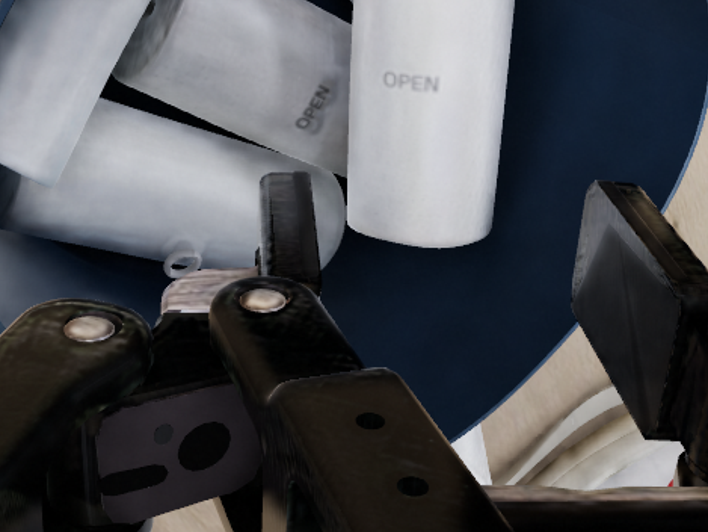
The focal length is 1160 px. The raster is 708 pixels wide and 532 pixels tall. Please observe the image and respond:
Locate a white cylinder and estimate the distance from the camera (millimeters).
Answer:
(421, 165), 240 millimeters

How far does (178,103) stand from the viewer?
24.8 centimetres

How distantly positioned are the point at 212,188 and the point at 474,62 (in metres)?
0.065

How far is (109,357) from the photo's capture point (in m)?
0.112

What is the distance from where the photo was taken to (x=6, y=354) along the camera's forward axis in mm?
110

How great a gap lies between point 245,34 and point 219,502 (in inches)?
5.31

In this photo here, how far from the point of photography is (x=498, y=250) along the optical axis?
0.260 meters

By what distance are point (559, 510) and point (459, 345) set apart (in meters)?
0.152

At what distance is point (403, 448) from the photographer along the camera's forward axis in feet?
0.307

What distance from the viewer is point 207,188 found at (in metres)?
0.256

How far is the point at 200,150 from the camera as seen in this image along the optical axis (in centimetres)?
25.9

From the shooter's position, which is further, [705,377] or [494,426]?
[494,426]

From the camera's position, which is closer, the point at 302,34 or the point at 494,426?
the point at 302,34

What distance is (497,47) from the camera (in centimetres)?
23.5

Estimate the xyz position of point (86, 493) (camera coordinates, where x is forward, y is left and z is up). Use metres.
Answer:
(0.120, 0.028, -0.024)

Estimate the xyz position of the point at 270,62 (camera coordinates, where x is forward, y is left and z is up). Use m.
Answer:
(0.246, 0.018, 0.043)

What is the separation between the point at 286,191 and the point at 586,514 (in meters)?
0.072

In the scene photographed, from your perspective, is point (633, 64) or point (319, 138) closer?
point (633, 64)
